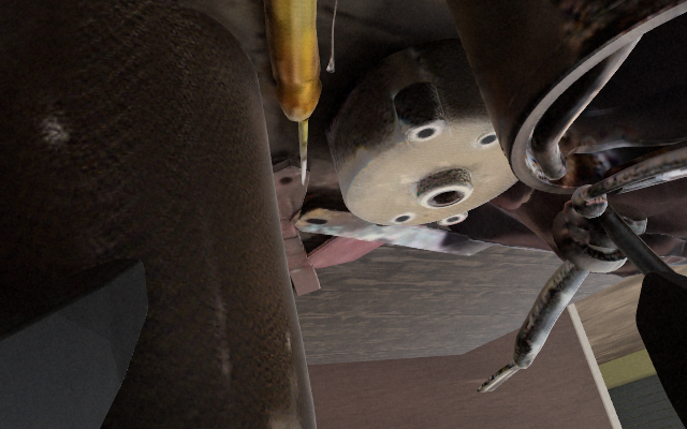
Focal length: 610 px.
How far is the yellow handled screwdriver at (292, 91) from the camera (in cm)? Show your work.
True span ≈ 1.6 cm
Edges: (275, 93), (320, 90)
Span in the image = √((320 − 275)² + (93 − 90)²) = 45 px
Depth = focal length × true span / span in the image = 610 × 1.6 / 45 = 21.7 cm
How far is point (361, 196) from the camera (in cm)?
24.3
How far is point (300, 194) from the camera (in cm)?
29.6
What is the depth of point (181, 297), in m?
0.138
